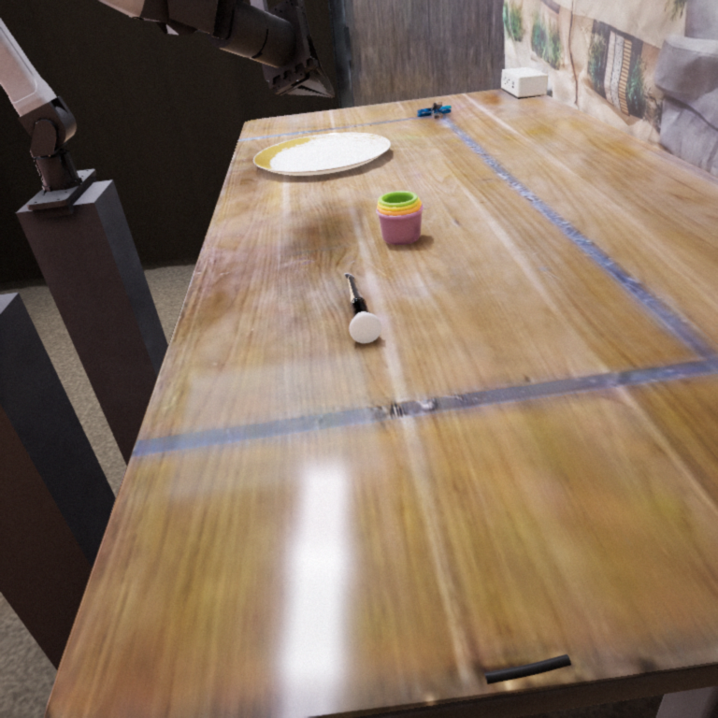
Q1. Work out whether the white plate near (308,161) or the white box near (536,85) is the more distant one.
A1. white box

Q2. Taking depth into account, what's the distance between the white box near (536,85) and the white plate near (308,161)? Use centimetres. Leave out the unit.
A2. 63.7

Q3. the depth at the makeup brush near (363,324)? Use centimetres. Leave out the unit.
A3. 55.7

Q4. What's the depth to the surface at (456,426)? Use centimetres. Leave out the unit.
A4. 45.5

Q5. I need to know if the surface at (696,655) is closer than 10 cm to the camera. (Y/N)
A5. N.

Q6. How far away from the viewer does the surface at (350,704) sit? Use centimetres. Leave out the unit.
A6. 29.2

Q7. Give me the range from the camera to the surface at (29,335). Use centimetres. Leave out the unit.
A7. 77.2

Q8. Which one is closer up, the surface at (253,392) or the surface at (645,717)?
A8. surface at (253,392)

